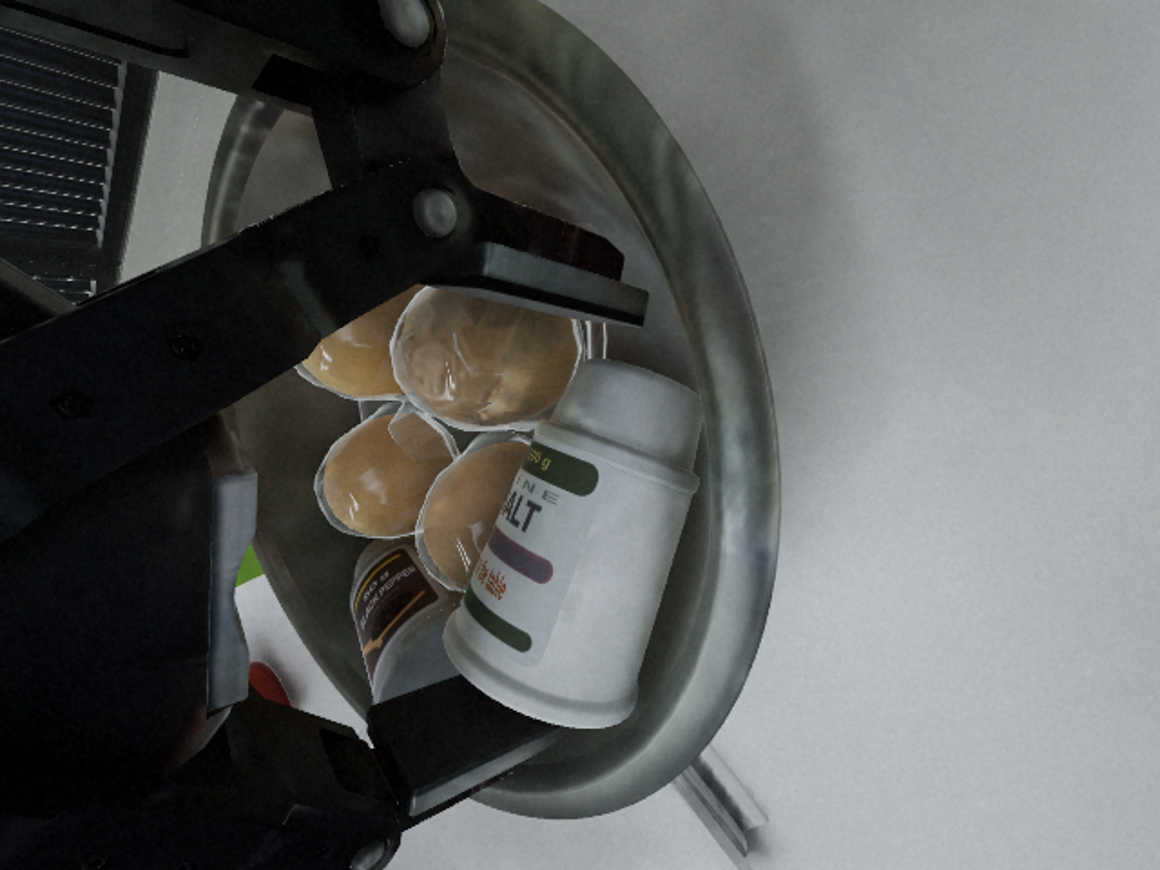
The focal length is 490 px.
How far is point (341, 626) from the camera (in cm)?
17.8
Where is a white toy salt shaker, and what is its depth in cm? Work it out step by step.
Pixel: (618, 428)
Edge pixels: (525, 715), (627, 364)
Apparent size = √((627 - 525)² + (715 - 364)²) = 366 px
Real size ≈ 6.7 cm
Depth = focal length × real size / apparent size = 490 × 6.7 / 366 = 9.0 cm
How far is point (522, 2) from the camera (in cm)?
7.7
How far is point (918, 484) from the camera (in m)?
0.125
